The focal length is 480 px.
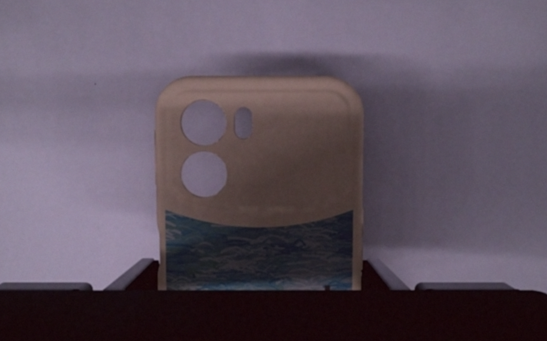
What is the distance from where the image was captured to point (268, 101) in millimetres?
183

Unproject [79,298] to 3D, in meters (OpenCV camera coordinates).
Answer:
(-0.044, 0.029, 0.109)

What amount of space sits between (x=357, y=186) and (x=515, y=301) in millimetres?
86

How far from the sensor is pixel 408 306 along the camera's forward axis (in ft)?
0.341

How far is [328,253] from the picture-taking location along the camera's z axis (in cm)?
18.8

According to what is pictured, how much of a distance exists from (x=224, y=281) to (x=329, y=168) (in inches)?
2.38

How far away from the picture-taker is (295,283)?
189 mm

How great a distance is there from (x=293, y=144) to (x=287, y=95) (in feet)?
0.061

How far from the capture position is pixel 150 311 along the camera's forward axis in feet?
0.328

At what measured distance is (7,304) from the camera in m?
0.105

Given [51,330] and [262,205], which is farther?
[262,205]

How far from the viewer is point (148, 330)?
9.0cm

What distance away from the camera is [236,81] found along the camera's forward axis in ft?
0.604

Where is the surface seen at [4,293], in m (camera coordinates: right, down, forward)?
(-0.063, 0.029, 0.113)

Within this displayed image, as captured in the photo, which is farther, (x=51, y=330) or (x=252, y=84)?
(x=252, y=84)

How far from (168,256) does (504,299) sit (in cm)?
12.3
